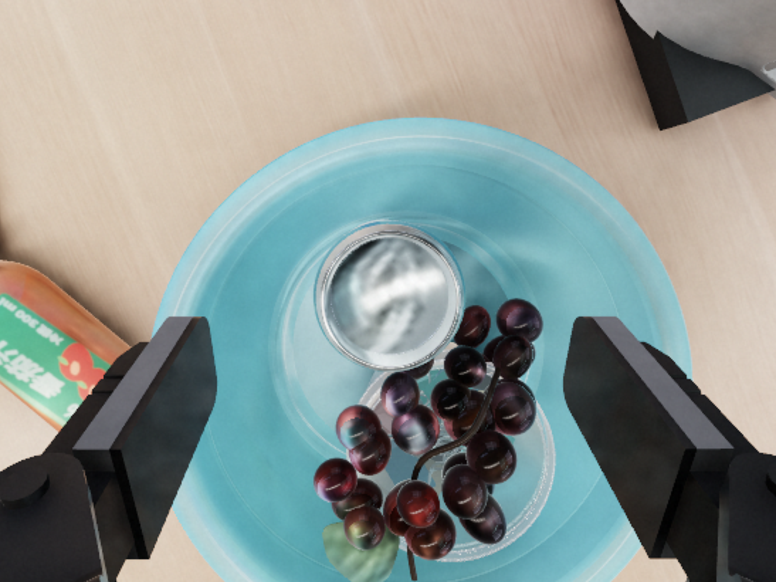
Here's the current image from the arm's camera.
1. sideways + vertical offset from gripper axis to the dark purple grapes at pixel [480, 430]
I'd say 39mm to the right and 83mm down.
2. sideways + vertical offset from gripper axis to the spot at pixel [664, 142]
I'd say 163mm to the right and 6mm up.
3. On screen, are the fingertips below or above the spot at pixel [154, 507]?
In the shot, the fingertips are above the spot at pixel [154, 507].
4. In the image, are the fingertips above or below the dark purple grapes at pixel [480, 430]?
The fingertips appear above the dark purple grapes at pixel [480, 430] in the image.
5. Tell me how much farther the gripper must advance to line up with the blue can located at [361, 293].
62mm more.
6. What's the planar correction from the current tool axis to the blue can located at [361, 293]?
Move 7mm to the left and 21mm down.
